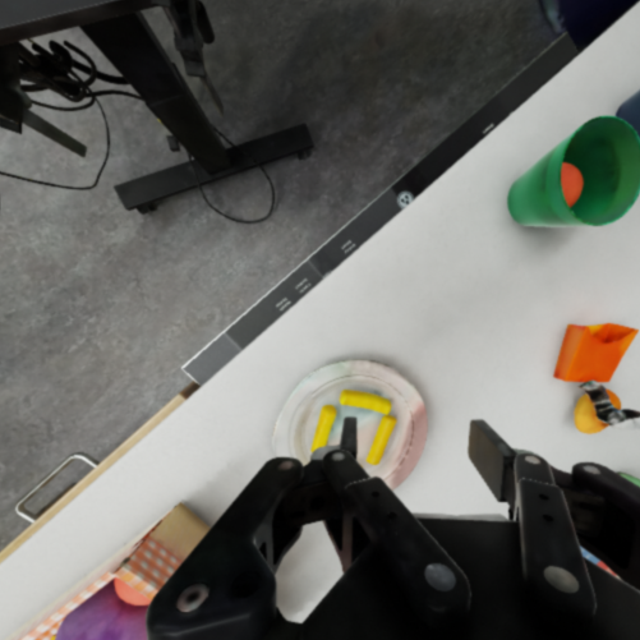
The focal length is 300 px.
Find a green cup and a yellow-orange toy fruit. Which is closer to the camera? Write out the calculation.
Green cup: at (535, 196), depth ≈ 25.9 cm
Yellow-orange toy fruit: at (592, 411), depth ≈ 33.8 cm
Compare the depths: 25.9 < 33.8
Closer: green cup
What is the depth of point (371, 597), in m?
0.063
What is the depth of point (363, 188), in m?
1.106
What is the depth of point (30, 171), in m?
0.913
